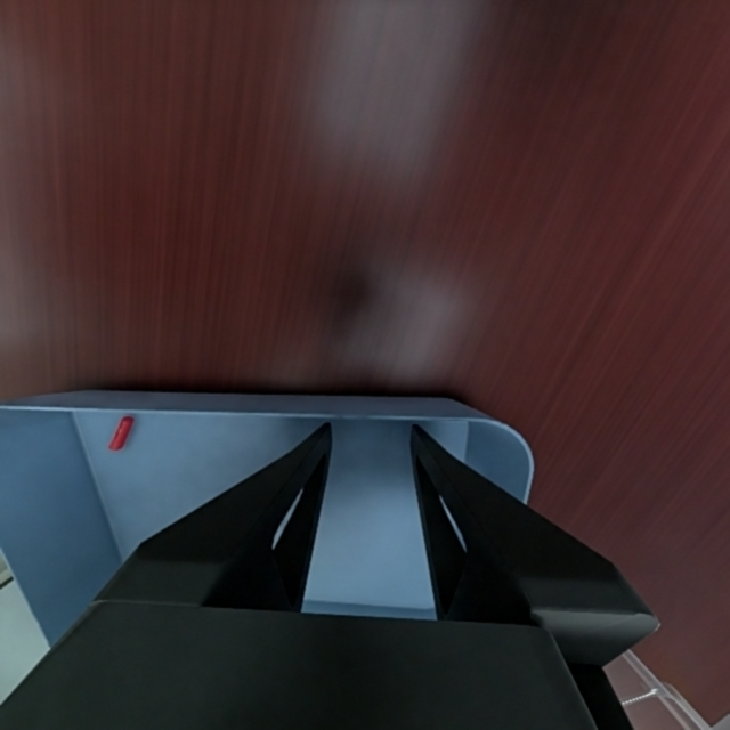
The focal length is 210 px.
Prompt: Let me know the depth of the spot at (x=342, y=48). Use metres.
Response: 0.091 metres

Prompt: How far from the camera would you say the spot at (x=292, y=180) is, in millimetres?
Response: 104 millimetres

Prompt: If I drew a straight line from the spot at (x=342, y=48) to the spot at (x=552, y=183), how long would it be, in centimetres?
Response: 10.9 centimetres

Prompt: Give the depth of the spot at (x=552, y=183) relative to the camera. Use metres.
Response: 0.098 metres

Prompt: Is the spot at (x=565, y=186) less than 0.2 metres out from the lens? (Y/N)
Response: Y

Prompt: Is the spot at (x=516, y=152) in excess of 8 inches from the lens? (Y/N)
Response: N

